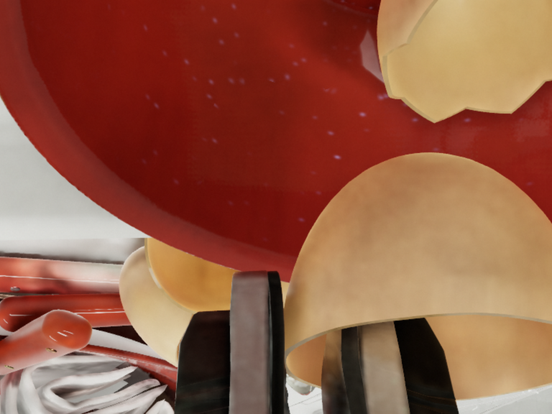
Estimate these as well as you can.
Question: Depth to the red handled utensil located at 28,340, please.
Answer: 27.0 cm

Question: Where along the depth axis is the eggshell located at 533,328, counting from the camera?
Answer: 12.6 cm

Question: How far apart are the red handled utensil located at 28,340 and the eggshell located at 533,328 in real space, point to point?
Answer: 19.2 cm

